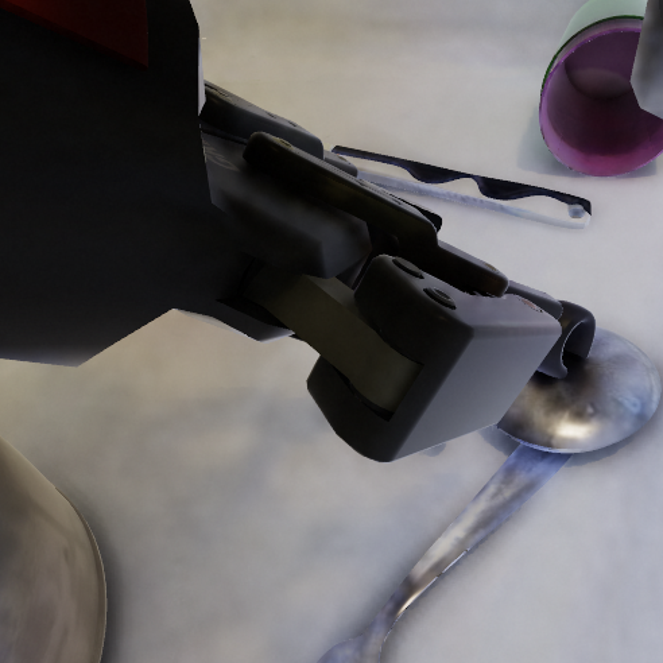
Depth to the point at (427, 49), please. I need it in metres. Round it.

0.52

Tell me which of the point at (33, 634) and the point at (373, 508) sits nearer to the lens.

point at (33, 634)

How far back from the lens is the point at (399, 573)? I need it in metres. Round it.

0.25

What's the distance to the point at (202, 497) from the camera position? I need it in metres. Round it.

0.29

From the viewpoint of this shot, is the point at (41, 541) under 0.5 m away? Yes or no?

yes

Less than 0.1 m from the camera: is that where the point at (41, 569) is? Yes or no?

no

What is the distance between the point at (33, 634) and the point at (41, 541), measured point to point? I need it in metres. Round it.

0.03

